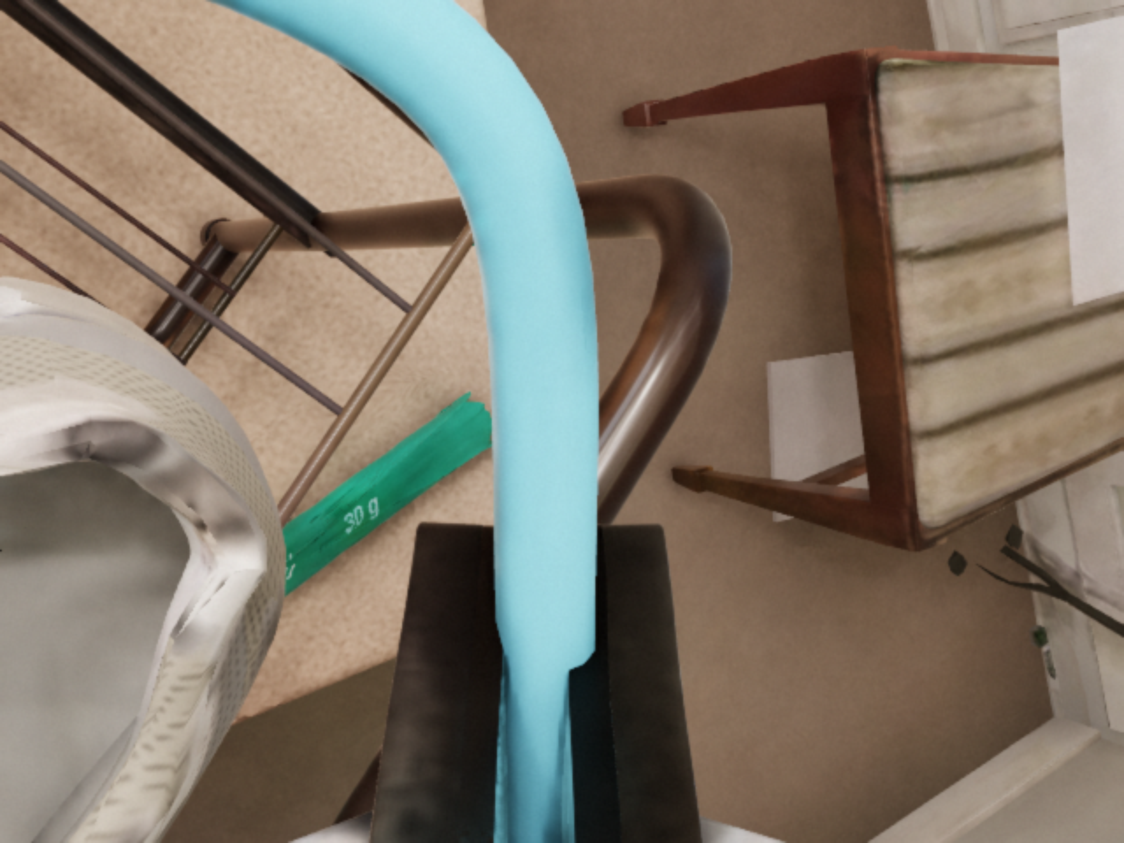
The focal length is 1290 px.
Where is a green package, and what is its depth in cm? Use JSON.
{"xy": [367, 489], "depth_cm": 62.8}
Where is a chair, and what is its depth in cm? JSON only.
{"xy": [917, 211], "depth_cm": 125.0}
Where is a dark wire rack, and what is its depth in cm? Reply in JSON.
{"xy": [431, 222], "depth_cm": 37.3}
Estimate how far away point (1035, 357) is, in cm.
135.8
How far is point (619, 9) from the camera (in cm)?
158.7
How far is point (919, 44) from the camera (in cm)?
183.8
